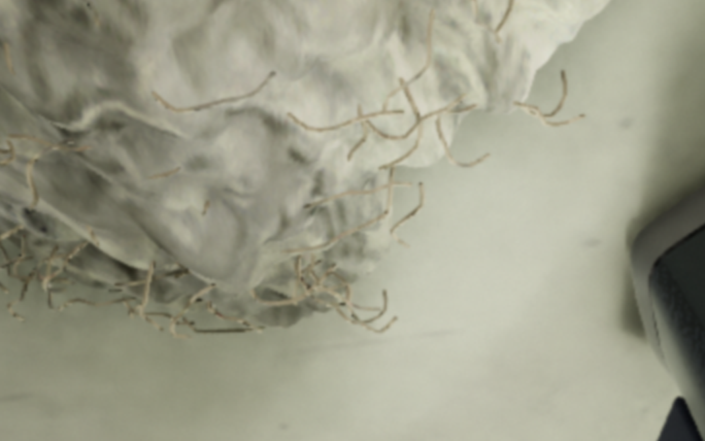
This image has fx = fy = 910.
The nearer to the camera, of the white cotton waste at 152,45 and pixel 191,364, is the white cotton waste at 152,45.
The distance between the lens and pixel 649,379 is 7.8 in.
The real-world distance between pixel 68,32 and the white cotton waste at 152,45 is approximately 0.4 in.
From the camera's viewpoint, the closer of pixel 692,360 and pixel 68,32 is pixel 68,32.
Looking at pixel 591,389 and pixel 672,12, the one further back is pixel 591,389.
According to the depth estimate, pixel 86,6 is 3.9 in from the camera.
